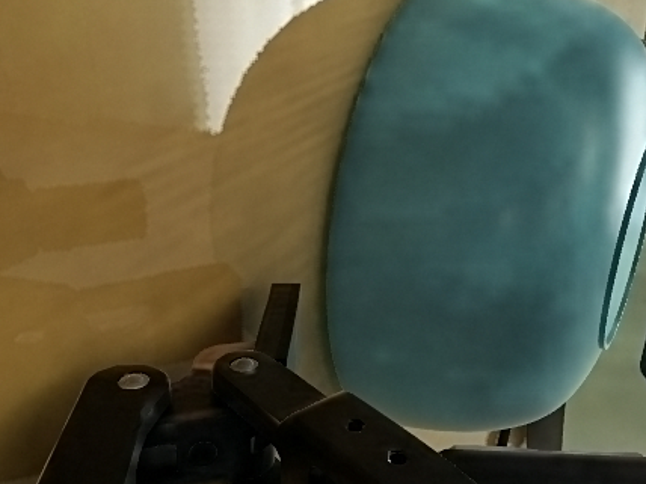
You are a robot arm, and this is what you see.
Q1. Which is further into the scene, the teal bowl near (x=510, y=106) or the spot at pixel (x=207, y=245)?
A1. Probably the teal bowl near (x=510, y=106).

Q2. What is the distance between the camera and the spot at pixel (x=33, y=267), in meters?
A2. Looks like 0.106 meters.

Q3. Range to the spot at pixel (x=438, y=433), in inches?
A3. It's 12.9 inches away.

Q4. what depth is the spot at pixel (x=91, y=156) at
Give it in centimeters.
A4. About 11.2 centimeters from the camera.

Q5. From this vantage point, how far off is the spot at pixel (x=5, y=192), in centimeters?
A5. The camera is 9.9 centimeters from the spot at pixel (x=5, y=192).

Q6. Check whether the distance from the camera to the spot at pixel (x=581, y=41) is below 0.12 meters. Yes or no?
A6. No.

